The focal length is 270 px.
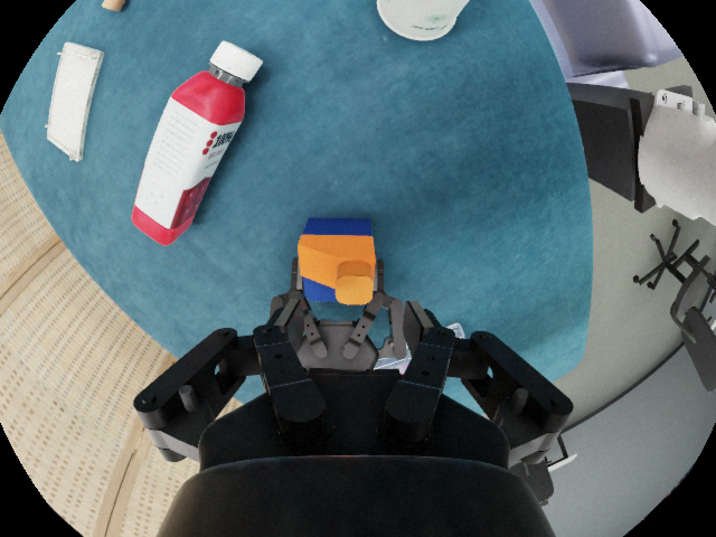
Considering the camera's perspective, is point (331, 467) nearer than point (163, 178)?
Yes

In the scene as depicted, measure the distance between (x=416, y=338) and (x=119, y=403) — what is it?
762mm

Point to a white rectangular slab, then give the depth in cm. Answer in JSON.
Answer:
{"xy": [77, 154], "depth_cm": 18.6}

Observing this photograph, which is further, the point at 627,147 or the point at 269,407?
the point at 627,147

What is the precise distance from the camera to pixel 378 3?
0.479 ft

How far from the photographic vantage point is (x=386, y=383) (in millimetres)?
79

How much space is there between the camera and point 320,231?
0.241m

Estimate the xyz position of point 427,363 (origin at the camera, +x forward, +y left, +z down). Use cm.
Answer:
(8.0, -2.2, 3.0)

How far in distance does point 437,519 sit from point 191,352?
9.9cm

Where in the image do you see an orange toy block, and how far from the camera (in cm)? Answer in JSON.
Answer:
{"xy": [355, 280], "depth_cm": 19.1}

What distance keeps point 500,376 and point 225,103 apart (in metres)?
0.234

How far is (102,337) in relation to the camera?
460mm

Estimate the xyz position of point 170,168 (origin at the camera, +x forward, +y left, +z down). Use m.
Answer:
(0.173, 0.154, -0.082)

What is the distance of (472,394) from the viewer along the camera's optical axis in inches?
3.94

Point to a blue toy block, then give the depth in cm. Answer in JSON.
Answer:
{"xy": [322, 224], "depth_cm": 25.3}

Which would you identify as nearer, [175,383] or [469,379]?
[175,383]

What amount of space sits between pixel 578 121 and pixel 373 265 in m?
0.424

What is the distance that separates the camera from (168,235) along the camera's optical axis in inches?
8.30

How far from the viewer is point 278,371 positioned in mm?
74

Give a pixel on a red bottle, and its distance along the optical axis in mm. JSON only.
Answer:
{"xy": [205, 138], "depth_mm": 164}

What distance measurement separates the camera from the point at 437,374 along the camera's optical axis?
0.243 feet
